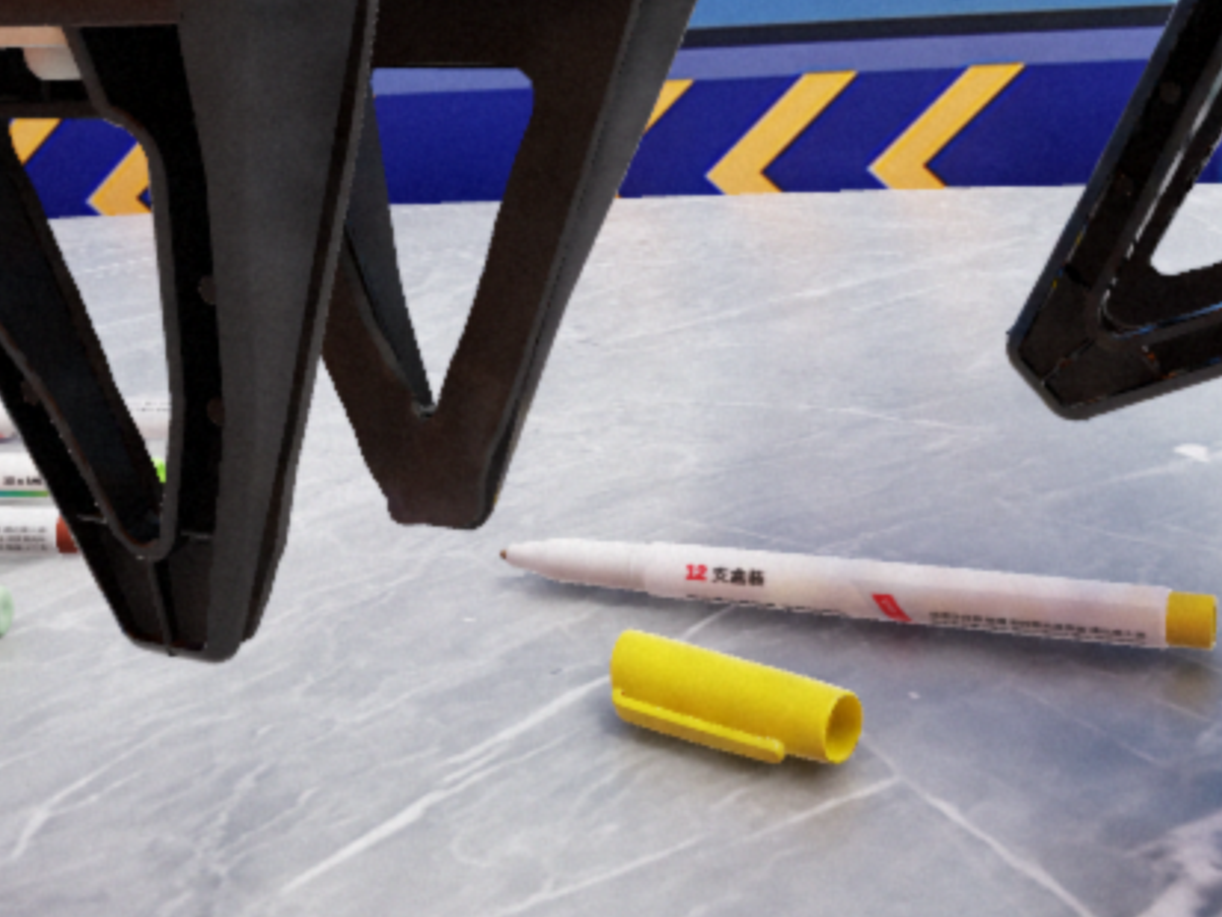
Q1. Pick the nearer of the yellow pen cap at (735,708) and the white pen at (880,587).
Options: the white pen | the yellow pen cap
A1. the yellow pen cap

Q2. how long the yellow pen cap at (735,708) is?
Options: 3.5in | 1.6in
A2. 1.6in

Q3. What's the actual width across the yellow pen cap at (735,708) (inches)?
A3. 0.5in

